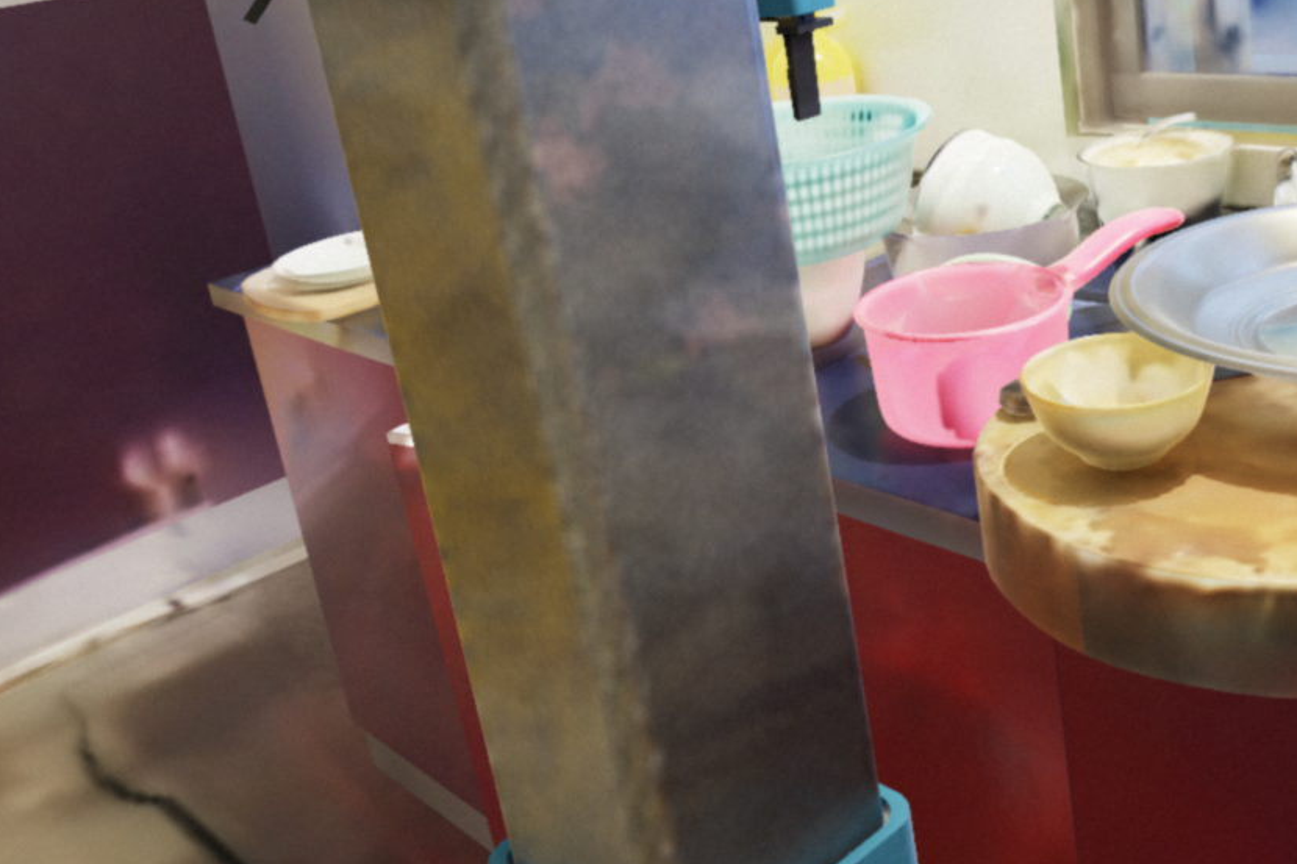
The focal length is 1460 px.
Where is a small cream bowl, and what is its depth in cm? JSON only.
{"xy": [1079, 378], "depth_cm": 93.9}
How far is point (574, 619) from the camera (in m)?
0.53
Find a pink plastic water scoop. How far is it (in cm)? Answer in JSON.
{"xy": [927, 367], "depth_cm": 108.9}
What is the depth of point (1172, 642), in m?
0.78
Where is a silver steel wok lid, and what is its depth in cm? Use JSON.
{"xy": [1252, 303], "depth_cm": 103.6}
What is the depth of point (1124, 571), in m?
0.79
